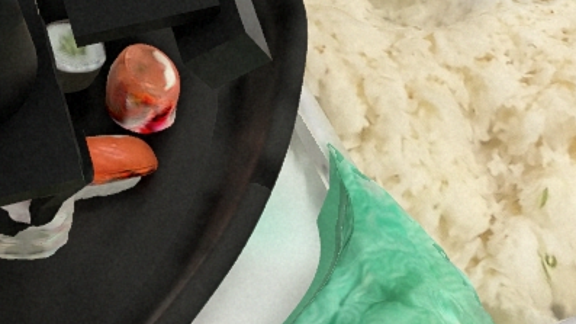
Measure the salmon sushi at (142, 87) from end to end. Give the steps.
Physical size ≈ 4.4 cm
Edge pixels: (135, 131), (150, 46)
Apparent size = √((150 − 135)² + (131 − 46)²) = 86 px
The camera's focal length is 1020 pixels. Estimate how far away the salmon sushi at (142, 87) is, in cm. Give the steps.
Distance from the camera = focal length × physical size ÷ apparent size = 1020 × 4.4 ÷ 86 = 52.2 cm
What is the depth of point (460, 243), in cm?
58.5
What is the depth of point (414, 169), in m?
0.588
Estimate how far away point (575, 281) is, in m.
0.592
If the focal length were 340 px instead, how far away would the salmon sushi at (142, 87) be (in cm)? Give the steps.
Distance from the camera = focal length × physical size ÷ apparent size = 340 × 4.4 ÷ 86 = 17.4 cm
